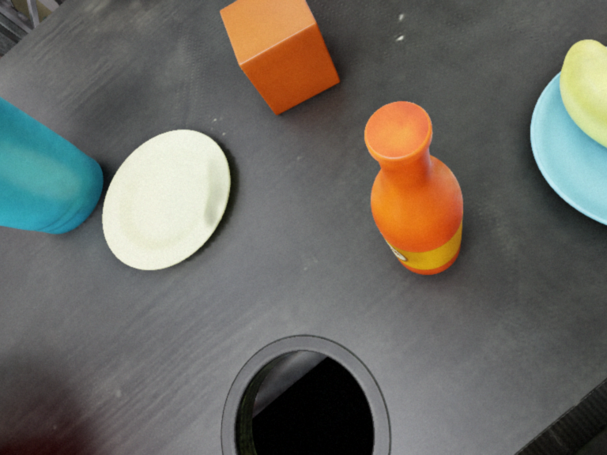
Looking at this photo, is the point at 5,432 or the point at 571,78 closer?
the point at 571,78

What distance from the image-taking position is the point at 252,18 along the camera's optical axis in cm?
21.0

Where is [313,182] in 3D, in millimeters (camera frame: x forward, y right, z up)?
(221, 7, 27)

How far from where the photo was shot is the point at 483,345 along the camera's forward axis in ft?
0.532

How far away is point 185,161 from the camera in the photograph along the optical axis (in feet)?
0.849

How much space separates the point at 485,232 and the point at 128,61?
305 mm

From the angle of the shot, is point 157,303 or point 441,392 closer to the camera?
point 441,392

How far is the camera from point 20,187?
0.233 meters

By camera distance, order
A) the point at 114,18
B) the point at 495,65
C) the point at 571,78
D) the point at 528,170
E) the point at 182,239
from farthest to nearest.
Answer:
the point at 114,18
the point at 182,239
the point at 495,65
the point at 528,170
the point at 571,78

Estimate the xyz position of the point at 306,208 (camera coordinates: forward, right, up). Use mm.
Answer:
(218, 3, 11)

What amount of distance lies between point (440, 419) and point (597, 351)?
0.073 meters

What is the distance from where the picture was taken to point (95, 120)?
311 mm

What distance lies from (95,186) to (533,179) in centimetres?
27.9

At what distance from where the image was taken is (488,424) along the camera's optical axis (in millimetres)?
153

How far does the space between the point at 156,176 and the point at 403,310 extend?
0.615 feet

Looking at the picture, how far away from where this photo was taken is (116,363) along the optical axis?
23.4 centimetres

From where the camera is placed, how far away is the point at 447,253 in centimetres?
14.7
